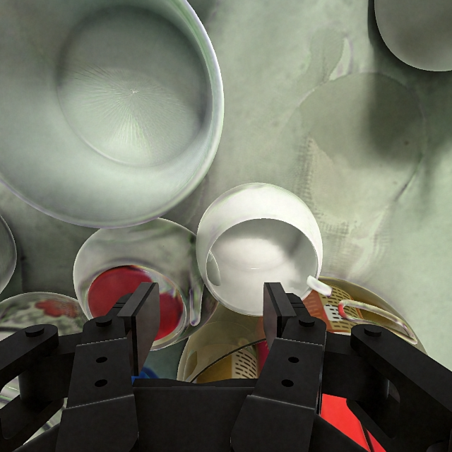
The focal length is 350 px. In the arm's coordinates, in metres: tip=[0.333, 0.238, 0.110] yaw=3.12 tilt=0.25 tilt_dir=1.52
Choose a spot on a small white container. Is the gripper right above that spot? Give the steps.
Small white container: pixel (277, 242)
Spot straight below the gripper: (220, 179)
Gap right in the image ≈ 0.055 m
Gap up in the image ≈ -0.063 m
Image right, in the arm's axes = (cos(yaw), sin(yaw)) = (cos(3.12), sin(3.12)) = (-1.000, 0.022)
Image up, in the arm's axes = (-sin(yaw), cos(yaw)) = (-0.022, -1.000)
Move = gap right × image right + gap up × image up = 0.055 × (-1.000, 0.022) + (-0.063) × (-0.022, -1.000) = (-0.054, 0.064) m
Target = tip + move = (0.333, 0.238) + (-0.054, 0.064) = (0.279, 0.302) m
Distance to move = √((-0.054)² + 0.064²) = 0.084 m
Lined up (within 0.02 m)? 0.084 ≥ 0.02, so no
